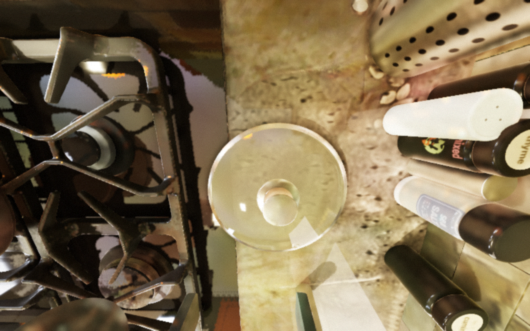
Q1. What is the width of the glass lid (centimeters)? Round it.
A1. 19 cm

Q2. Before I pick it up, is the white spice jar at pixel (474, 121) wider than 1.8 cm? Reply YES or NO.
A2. YES

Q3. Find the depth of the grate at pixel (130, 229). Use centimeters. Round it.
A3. 19 cm

